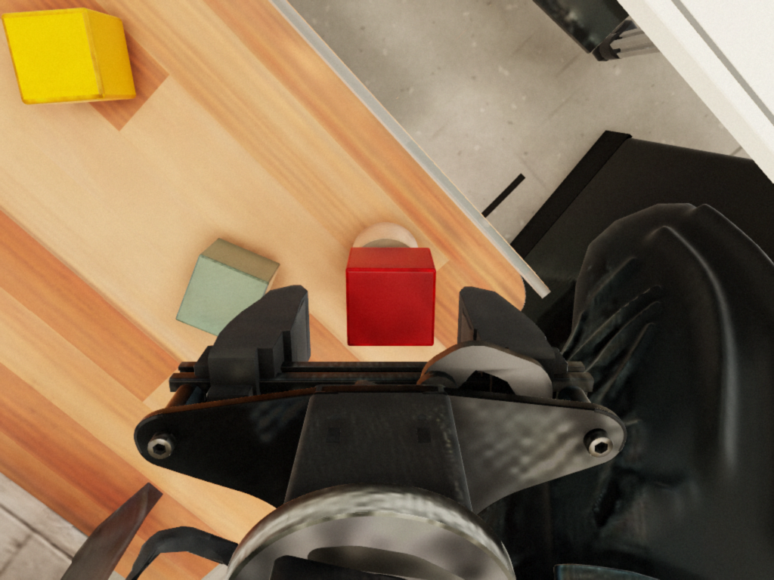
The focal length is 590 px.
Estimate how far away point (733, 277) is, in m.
0.35
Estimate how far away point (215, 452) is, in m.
0.12
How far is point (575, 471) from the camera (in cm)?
12.7
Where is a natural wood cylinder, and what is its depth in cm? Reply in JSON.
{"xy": [390, 233], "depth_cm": 23.2}
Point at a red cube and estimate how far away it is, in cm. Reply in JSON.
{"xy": [389, 300], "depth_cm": 20.2}
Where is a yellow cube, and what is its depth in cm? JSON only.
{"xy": [51, 73], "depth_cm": 20.5}
